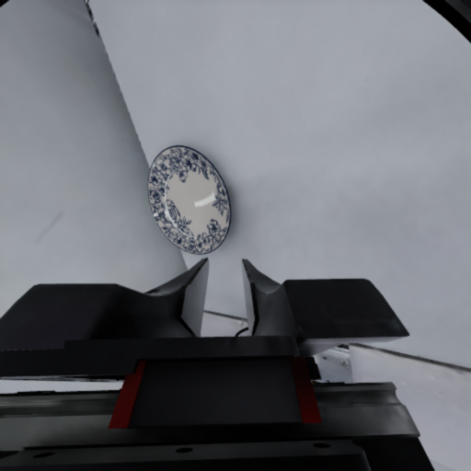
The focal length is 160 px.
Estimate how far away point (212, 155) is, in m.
0.28
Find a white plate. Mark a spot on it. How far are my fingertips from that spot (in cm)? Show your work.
Where the fingertips would meet: at (225, 258), depth: about 14.6 cm
White plate: at (201, 194), depth: about 31.1 cm
Forward = object depth - fingertip depth = 31.1 - 14.6 = 16.5 cm
Right of the fingertips: about -5.8 cm
Down from the fingertips: about -10.2 cm
Distance = sqrt(forward^2 + right^2 + down^2) = sqrt(16.5^2 + (-5.8)^2 + (-10.2)^2) = 20.2 cm
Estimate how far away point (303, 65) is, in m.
0.19
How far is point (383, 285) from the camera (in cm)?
23.0
